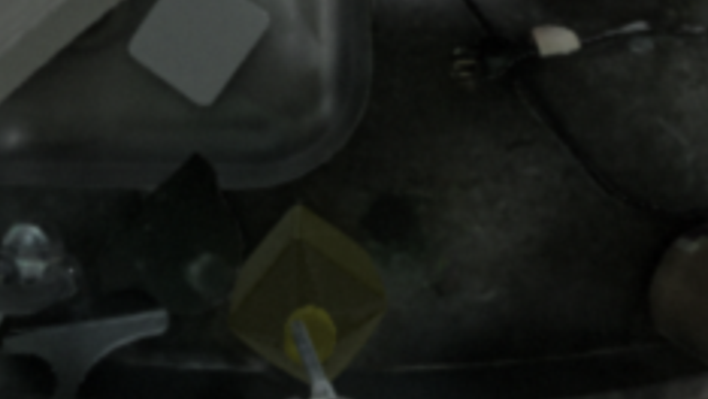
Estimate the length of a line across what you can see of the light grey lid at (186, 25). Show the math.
True size ≈ 10.0 cm
Edges: (155, 3), (239, 63)
Apparent size = sqrt((239 - 155)^2 + (63 - 3)^2) = 103 px
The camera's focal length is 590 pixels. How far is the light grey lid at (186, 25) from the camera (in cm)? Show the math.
Distance = focal length * true size / apparent size = 590 * 10.0 / 103 = 57.3 cm
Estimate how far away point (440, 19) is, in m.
0.404
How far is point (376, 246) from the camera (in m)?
0.411
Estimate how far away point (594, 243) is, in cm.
40.8
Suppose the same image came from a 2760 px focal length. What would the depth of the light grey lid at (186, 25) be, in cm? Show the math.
Distance = focal length * true size / apparent size = 2760 * 10.0 / 103 = 268.0 cm
